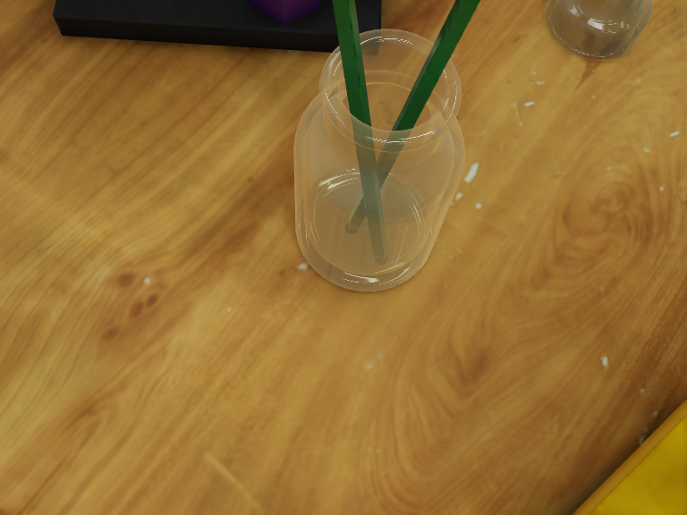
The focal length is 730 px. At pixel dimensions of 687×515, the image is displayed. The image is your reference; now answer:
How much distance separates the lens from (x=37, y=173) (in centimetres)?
25.4

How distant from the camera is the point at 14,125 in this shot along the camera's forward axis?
0.261 m

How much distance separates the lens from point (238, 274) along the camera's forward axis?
0.799 ft

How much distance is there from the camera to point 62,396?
22.5 cm

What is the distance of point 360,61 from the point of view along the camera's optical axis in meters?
0.177

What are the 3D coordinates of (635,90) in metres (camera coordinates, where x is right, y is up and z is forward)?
(0.112, 0.064, 0.281)

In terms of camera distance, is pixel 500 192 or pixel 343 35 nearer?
pixel 343 35

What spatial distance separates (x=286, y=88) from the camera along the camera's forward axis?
0.896 ft

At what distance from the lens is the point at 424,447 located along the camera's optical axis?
225 mm

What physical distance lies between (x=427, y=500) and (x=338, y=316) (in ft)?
0.207

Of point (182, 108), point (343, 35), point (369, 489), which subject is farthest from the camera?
point (182, 108)

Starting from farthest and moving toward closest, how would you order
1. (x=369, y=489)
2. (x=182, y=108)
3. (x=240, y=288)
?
(x=182, y=108), (x=240, y=288), (x=369, y=489)

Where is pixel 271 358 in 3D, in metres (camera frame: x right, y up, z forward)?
(-0.023, -0.032, 0.233)

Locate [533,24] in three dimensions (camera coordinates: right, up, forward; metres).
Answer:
(0.075, 0.093, 0.291)

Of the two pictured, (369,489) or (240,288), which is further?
(240,288)

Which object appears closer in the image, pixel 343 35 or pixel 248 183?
pixel 343 35

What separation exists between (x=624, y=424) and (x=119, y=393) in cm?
15.8

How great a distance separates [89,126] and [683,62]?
0.228 m

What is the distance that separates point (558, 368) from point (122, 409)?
0.138m

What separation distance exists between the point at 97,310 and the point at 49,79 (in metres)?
0.094

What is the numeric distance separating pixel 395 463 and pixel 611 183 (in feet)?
0.418

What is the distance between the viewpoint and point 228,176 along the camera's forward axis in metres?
0.258

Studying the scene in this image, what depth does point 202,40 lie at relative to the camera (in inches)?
10.84
